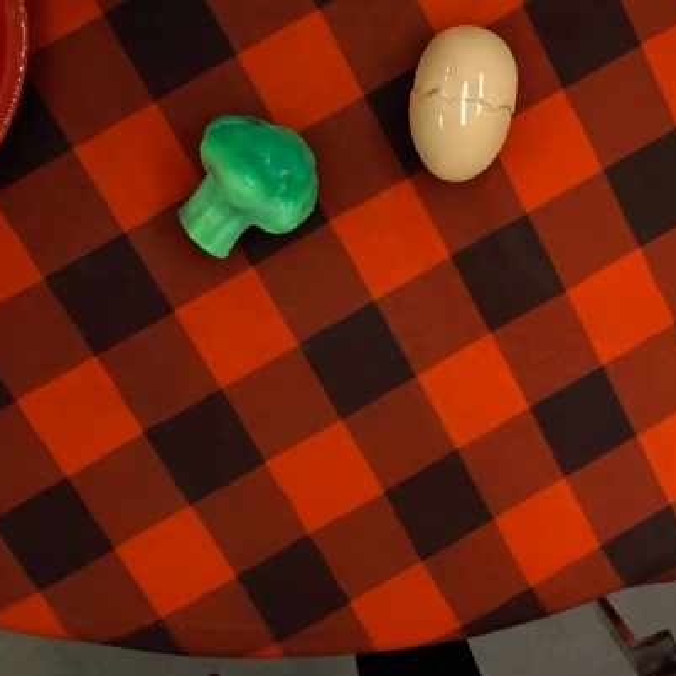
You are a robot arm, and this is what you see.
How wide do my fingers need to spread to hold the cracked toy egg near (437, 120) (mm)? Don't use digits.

Thirty-nine millimetres

